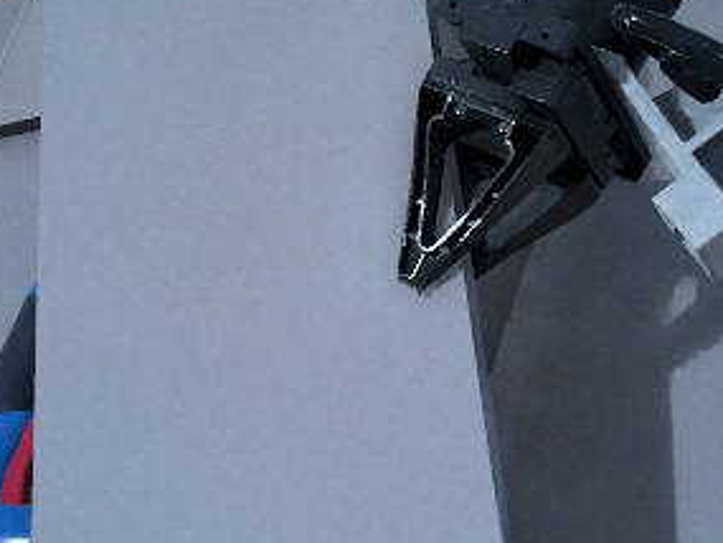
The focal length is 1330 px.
closer one (the spot at pixel (219, 178), the spot at pixel (21, 364))	the spot at pixel (219, 178)
the spot at pixel (457, 77) camera distance	19.8 in
depth to the spot at pixel (358, 290)	20.1 in
the spot at pixel (427, 156) depth (from camera)	19.8 in
estimated depth of the spot at pixel (135, 36)	24.6 in
lens-to-spot at pixel (498, 379) distance	23.2 in
